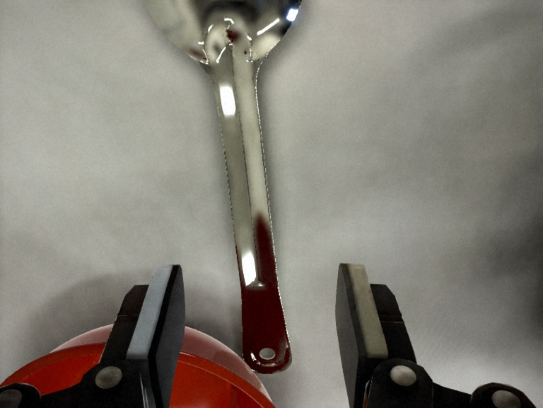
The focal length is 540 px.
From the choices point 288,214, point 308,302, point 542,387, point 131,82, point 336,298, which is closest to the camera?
point 336,298

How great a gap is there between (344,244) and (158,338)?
172mm

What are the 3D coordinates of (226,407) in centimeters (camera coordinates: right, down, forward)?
(-2.8, 12.5, 33.3)

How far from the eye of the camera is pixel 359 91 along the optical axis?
24.3 cm

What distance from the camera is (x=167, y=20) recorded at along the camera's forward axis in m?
0.208

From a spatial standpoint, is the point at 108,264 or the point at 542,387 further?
the point at 542,387

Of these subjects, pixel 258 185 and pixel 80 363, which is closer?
pixel 258 185

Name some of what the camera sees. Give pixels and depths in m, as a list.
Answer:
- large steel serving spoon [218,43]: 0.213 m

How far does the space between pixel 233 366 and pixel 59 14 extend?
179 millimetres

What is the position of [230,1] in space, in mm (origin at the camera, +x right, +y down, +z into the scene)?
(-15, -75, 200)

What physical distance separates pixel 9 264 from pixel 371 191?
0.196m

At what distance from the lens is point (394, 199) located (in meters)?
0.268

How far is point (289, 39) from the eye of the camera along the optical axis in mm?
233

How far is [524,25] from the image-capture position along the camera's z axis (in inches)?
8.96

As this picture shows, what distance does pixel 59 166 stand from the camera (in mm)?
264

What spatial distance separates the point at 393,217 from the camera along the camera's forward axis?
27.2 centimetres

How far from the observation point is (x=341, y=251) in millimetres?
282

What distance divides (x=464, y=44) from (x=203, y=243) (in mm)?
156
